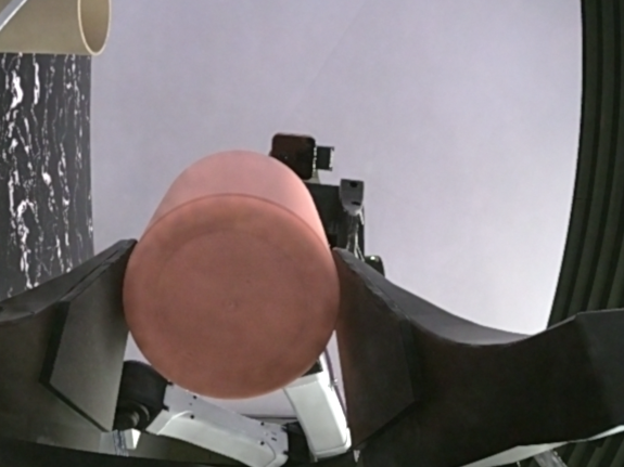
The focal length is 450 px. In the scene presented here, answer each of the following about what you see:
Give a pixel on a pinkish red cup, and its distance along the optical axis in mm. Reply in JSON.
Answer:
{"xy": [250, 319], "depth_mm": 121}

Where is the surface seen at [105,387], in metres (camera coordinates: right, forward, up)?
(-0.055, 0.110, -0.043)

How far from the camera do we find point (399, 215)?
84.4 cm

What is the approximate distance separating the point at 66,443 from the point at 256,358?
0.186ft

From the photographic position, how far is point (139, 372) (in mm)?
529

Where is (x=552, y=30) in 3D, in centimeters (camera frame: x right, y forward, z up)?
(51.8, 79.9, 41.2)

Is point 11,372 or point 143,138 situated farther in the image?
point 143,138

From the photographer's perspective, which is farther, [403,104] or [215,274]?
[403,104]

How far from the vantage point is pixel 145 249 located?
11.3 centimetres

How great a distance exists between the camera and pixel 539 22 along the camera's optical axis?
2.595 feet

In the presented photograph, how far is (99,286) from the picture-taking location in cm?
10.4

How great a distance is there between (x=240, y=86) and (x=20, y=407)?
745 millimetres

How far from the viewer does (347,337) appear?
131 millimetres

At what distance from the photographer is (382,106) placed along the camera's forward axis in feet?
2.595

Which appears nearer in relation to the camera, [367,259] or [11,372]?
[11,372]

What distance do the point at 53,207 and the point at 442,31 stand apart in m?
0.727

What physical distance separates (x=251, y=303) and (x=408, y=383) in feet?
0.171

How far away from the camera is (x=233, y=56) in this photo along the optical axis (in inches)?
28.92
